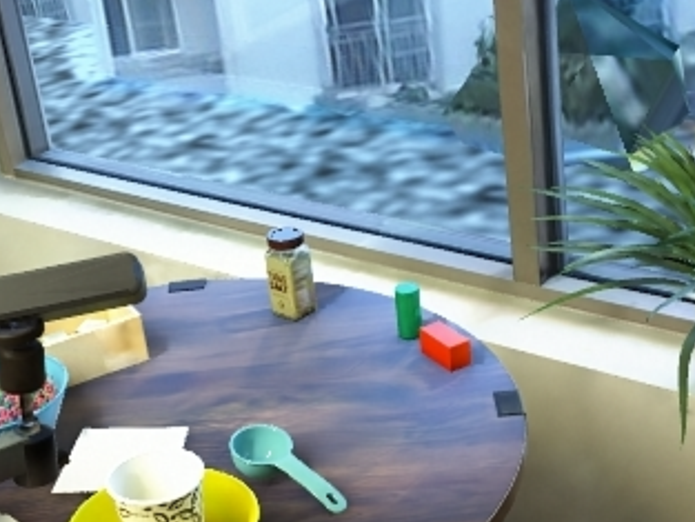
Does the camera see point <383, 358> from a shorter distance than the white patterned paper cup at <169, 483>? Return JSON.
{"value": false}
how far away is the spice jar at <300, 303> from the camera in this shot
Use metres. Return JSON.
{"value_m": 1.71}
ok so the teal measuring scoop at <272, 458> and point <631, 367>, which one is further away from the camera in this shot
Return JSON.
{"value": "point <631, 367>"}
